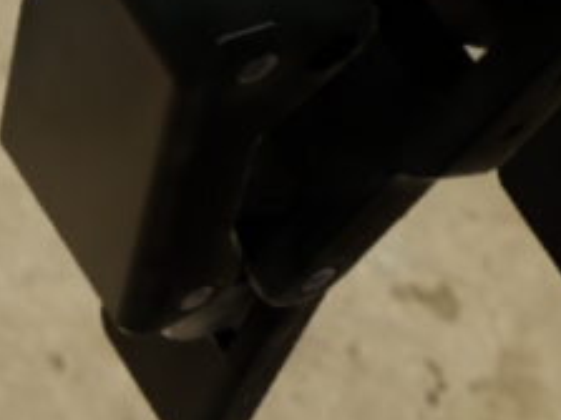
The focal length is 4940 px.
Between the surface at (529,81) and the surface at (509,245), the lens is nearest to the surface at (529,81).
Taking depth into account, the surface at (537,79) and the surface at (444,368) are 0.263 m apart.
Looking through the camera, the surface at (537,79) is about 0.490 m away.
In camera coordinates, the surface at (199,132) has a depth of 0.465 m.
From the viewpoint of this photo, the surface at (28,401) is 0.711 m away.
